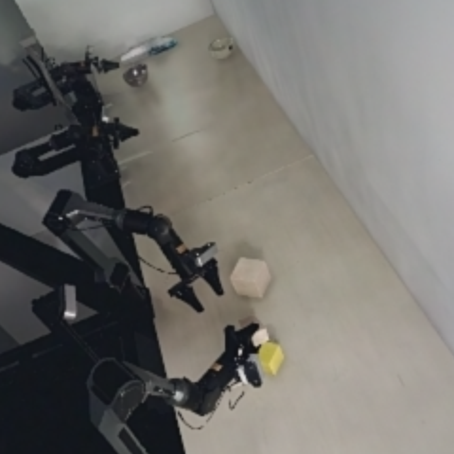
Query: What's the actual width across the largest pale wooden cube seen at x=244, y=280 (m)? Number only.
Result: 0.12
Query: How far is the largest pale wooden cube seen at x=244, y=280 from me, looking through this camera (m)? Number only.
Result: 1.63
